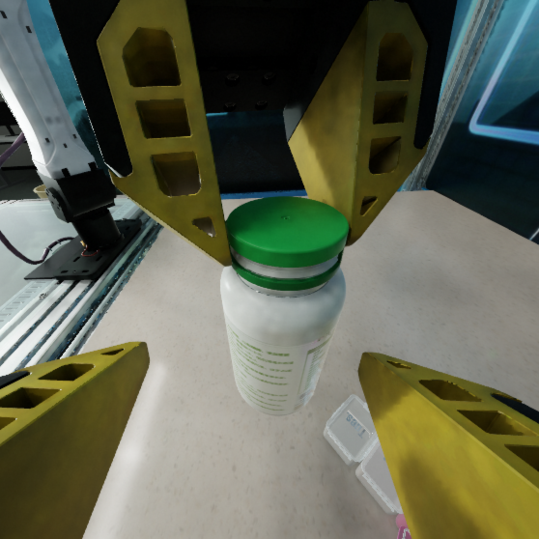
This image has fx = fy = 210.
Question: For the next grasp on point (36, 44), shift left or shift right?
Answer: Left

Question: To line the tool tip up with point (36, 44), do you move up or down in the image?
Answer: Up

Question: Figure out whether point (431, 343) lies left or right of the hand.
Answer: Right

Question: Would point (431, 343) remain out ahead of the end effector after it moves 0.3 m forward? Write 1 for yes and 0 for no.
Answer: 0

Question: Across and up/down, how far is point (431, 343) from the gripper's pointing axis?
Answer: Right: 0.196 m, then down: 0.101 m

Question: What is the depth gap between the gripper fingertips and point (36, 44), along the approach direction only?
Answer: 0.230 m

